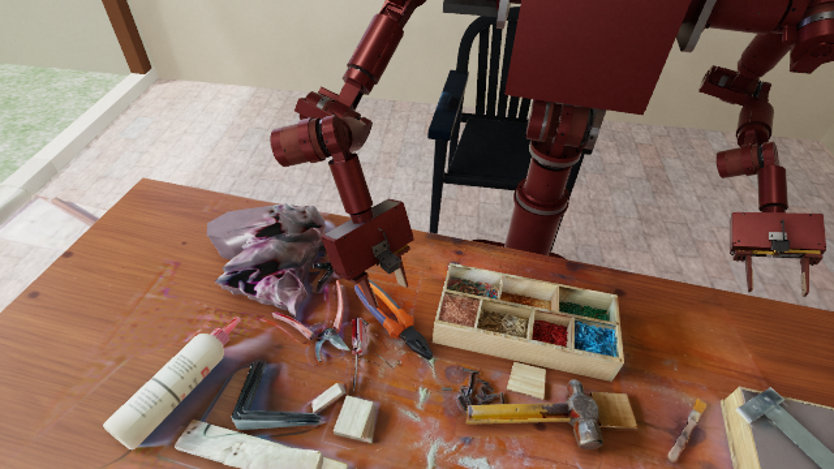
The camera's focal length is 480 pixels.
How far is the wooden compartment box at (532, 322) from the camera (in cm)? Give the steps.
Physical size ≈ 15.5 cm
Edges: (525, 362), (541, 280)
Apparent size = √((541 − 525)² + (362 − 280)²) = 84 px
Depth = focal length × physical size / apparent size = 480 × 15.5 / 84 = 88.6 cm
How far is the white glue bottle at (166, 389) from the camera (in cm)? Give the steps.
Physical size ≈ 5.6 cm
Edges: (153, 376), (179, 402)
Apparent size = √((179 − 153)² + (402 − 376)²) = 37 px
Depth = focal length × physical size / apparent size = 480 × 5.6 / 37 = 72.6 cm
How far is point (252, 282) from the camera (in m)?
0.896
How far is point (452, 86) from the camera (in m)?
1.874
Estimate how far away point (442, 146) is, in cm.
169.3
